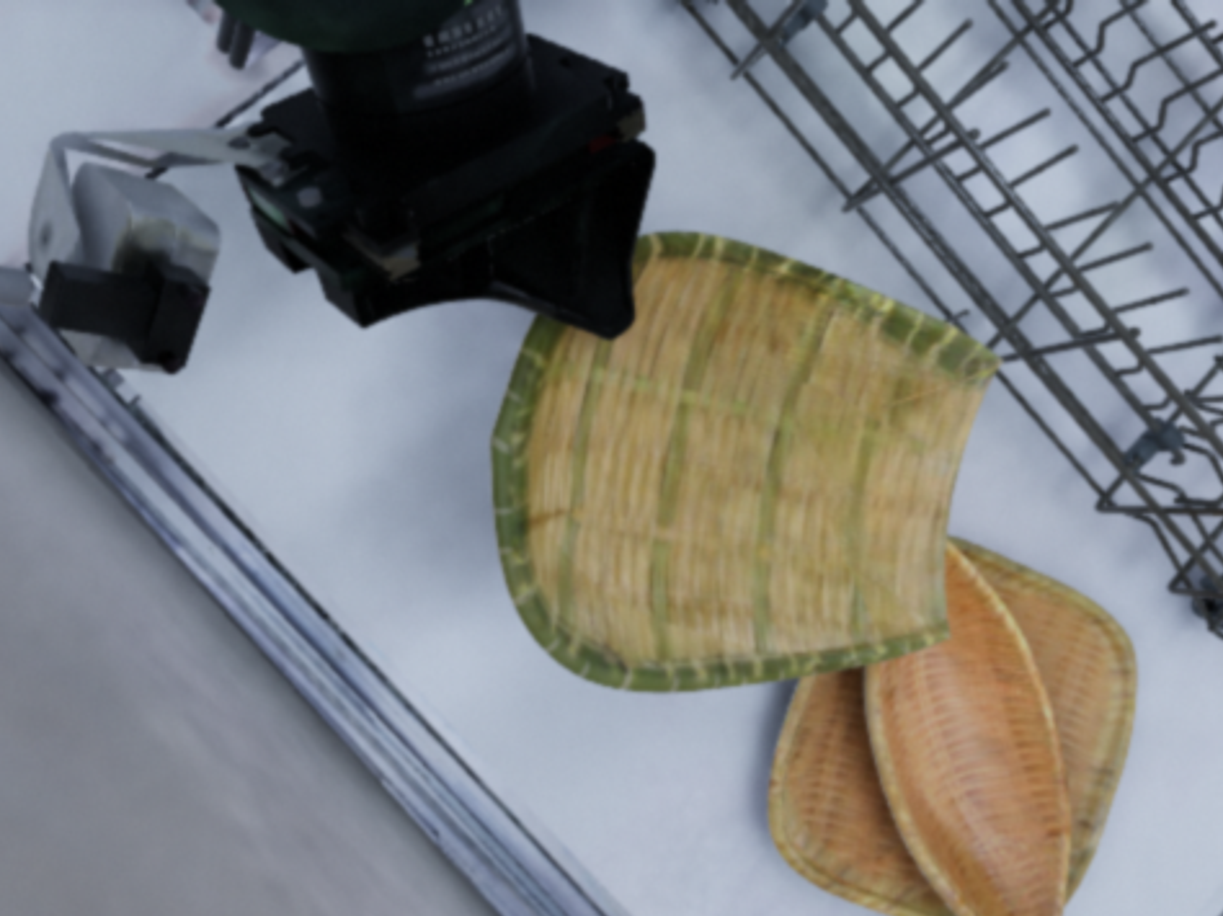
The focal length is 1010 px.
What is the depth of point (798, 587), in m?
0.424
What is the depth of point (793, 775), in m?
0.535
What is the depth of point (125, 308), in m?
0.229
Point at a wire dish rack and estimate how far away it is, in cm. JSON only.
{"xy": [1219, 610], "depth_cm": 59.8}
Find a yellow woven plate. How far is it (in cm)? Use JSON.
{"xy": [777, 442], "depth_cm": 42.0}
